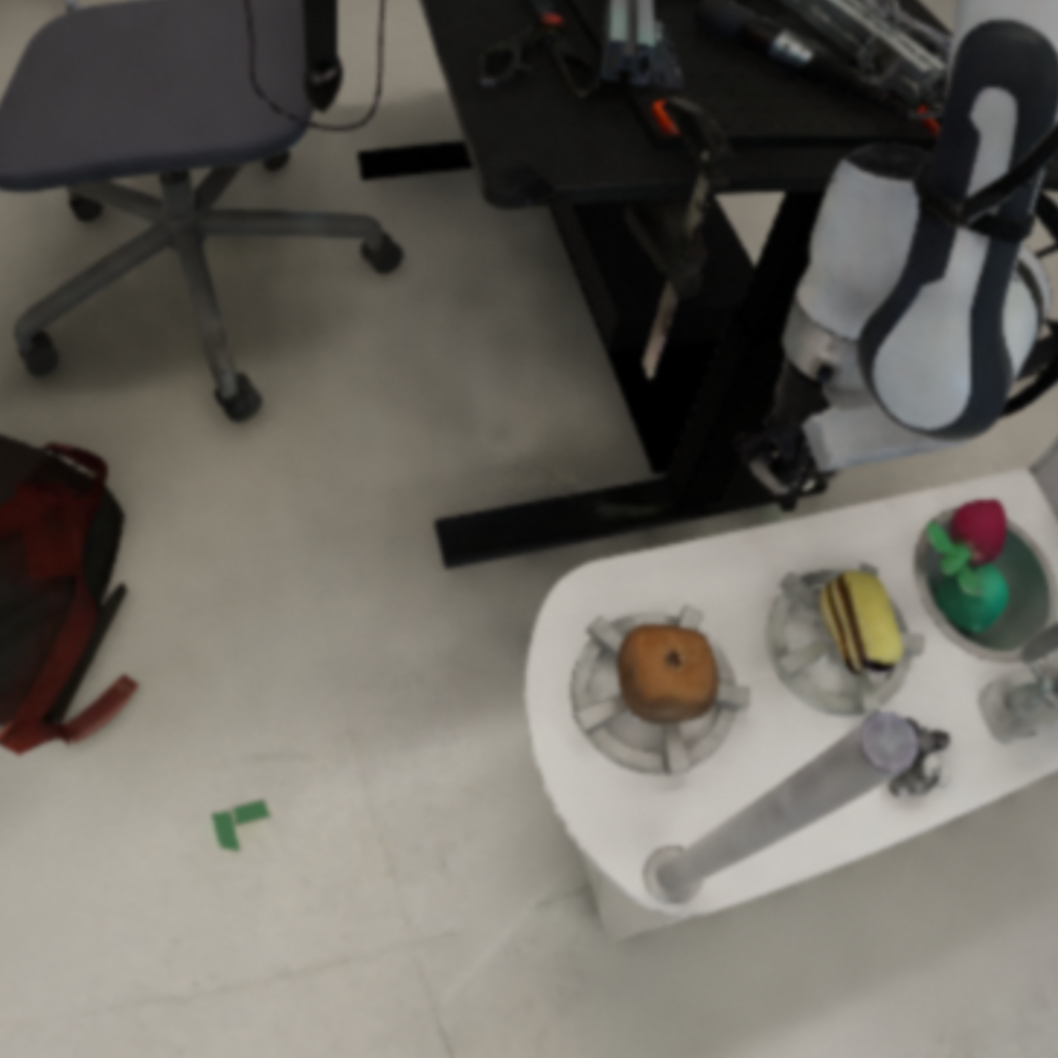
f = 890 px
Operator: Not the length, the width: how wide is the brown plushy at pixel (672, 681)? Use a full sentence.
Robot: From the image, the width of the brown plushy at pixel (672, 681) is estimated at 7.1 cm.
Operator: Now determine: the backpack or the brown plushy at pixel (672, 681), which is farther from the camera? Use a full sentence.
Robot: Given the backpack and the brown plushy at pixel (672, 681), the farther one from the lens is the backpack.
Operator: camera to the yellow striped plushy at pixel (853, 611) distance pls
Use a full sentence.
Robot: The estimated depth of the yellow striped plushy at pixel (853, 611) from the camera is 67.1 cm.
